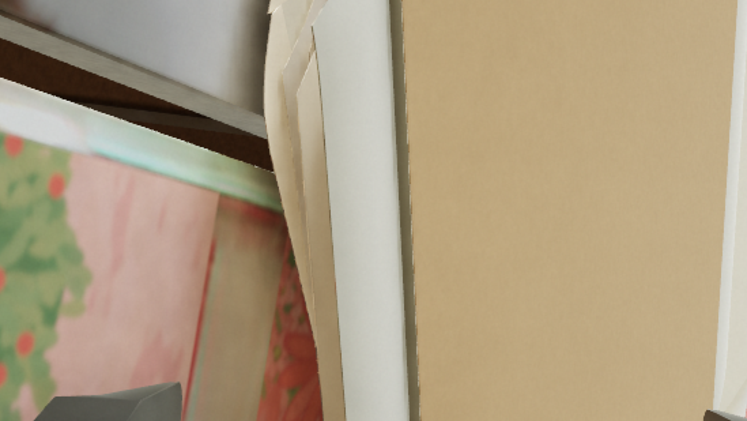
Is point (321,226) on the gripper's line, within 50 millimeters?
Yep
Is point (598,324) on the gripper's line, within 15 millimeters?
Nope
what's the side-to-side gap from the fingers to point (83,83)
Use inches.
Left: 5.2 inches
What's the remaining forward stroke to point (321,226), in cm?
About 3.0 centimeters
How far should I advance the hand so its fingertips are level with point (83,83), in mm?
About 311 millimeters
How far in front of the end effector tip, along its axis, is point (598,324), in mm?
About 66 millimeters
